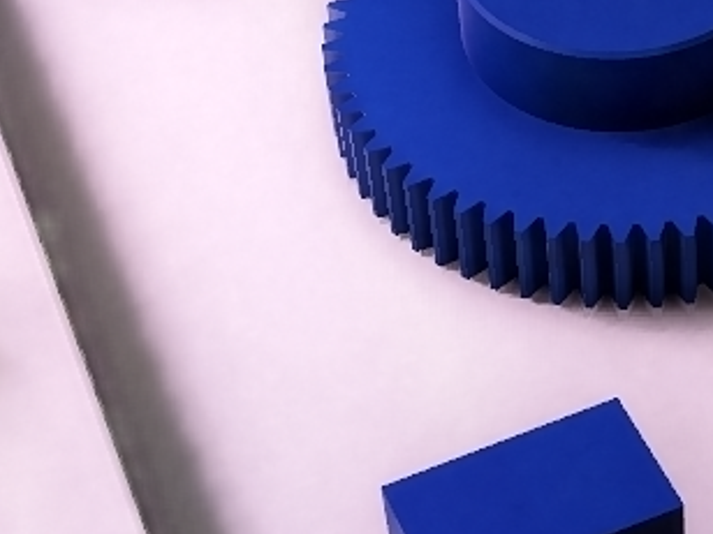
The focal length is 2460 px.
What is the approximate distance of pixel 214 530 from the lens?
230mm

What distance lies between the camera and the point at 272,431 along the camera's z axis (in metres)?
0.237

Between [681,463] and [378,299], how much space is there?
0.036m

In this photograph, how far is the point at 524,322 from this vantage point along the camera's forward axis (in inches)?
9.56

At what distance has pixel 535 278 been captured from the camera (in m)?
0.244

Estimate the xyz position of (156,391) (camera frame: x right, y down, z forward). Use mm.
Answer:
(-20, 12, 242)

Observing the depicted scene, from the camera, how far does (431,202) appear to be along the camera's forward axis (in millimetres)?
241

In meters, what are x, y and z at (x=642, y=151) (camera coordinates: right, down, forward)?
(0.028, -0.011, 0.242)

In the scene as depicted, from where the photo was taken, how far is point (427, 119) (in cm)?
24.9

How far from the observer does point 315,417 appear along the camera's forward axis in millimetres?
238

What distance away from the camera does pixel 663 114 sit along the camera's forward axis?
0.243 m

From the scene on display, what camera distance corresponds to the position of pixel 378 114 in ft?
0.820

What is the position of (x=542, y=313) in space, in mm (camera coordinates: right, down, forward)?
(18, 5, 243)
